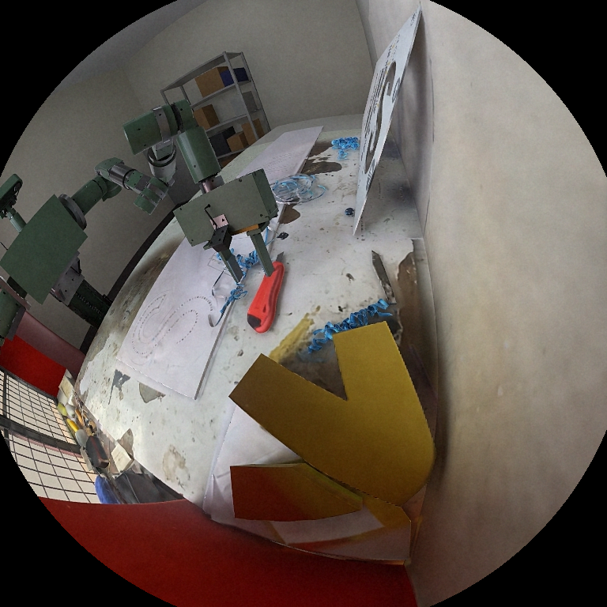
Query: How much farther from the camera is the curly blue ribbon at (346, 327) than the spot at (483, 158)? Answer in metres.
Result: About 0.211 metres.
Query: Please tell me the depth of the small brown-yellow block at (279, 503) as seen from the camera. Answer in metres.
Result: About 0.170 metres.
Query: Looking at this photo, what's the depth of the red utility knife at (260, 306)? Answer in metres.
Result: About 0.397 metres.
Query: Distance of the gold block letter at (366, 429) from the lens? Answer in metres.
Result: About 0.212 metres.
Query: From the camera, how far is the dark blade at (378, 272)? Answer in metres.
Result: About 0.393 metres.
Query: What distance separates the dark blade at (378, 272) from the curly blue ribbon at (346, 327)? Answer in metres.
Result: About 0.133 metres.
Query: Is the spot at (510, 190) nearer the camera than the spot at (252, 438), or is it the reverse?
Result: The spot at (510, 190).
